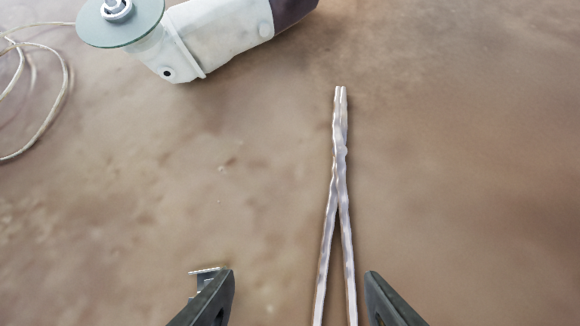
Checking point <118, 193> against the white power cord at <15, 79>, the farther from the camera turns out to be the white power cord at <15, 79>.
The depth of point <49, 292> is 19 centimetres.
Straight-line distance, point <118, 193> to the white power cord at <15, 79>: 25 centimetres.
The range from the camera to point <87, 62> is 28 centimetres.
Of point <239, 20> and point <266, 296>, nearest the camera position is point <266, 296>.
